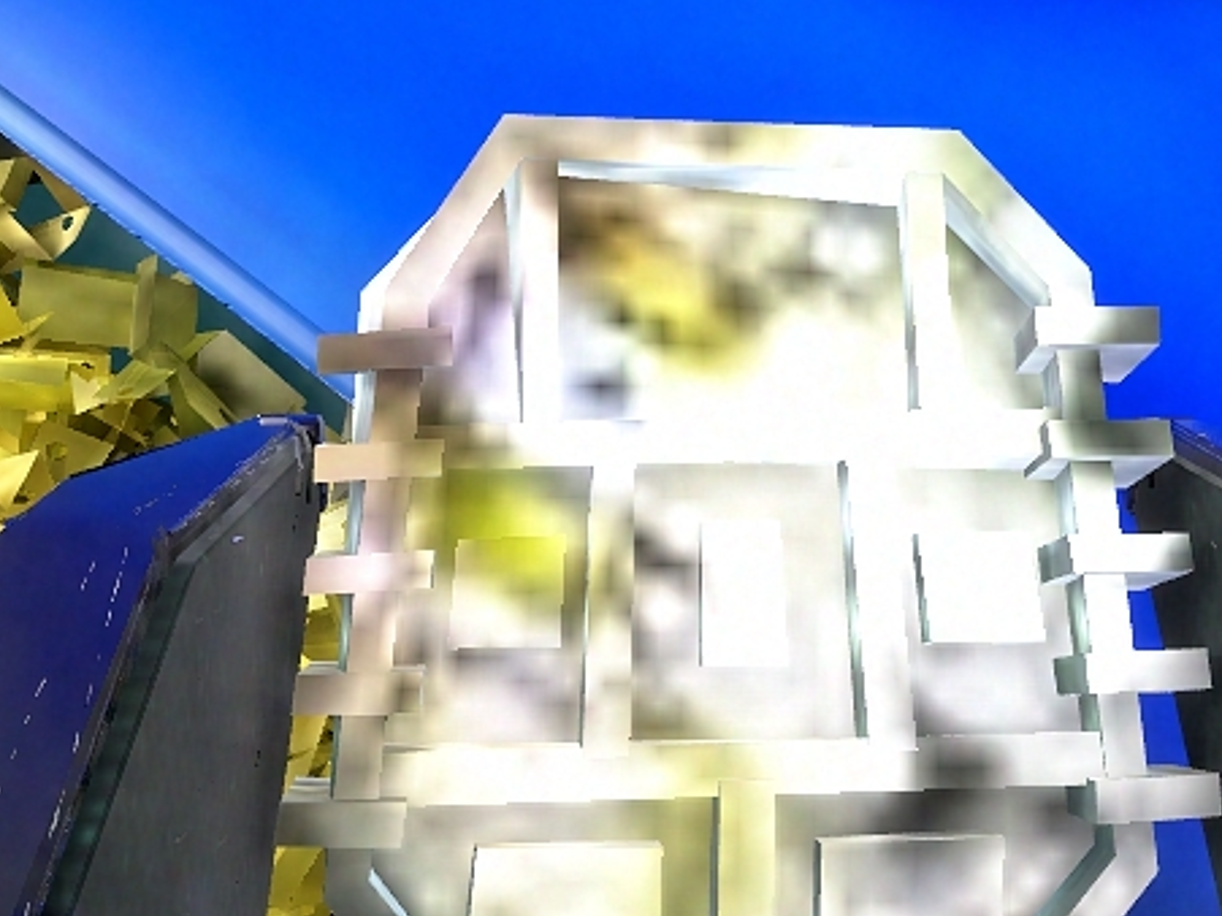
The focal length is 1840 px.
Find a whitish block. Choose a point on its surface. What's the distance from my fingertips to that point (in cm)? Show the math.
Where the fingertips would meet: pixel (730, 450), depth ≈ 10.6 cm
Whitish block: pixel (876, 559), depth ≈ 9.3 cm
Ahead = object depth − fingertip depth = 9.3 − 10.6 = -1.3 cm
Right of the fingertips ≈ 0.7 cm
Down from the fingertips ≈ 0.4 cm
Straight-line distance = √(ahead² + right² + down²) = √((-1.3)² + 0.7² + 0.4²) = 1.5 cm
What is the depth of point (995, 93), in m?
0.137
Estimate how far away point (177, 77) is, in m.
0.147
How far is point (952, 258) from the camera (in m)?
0.102
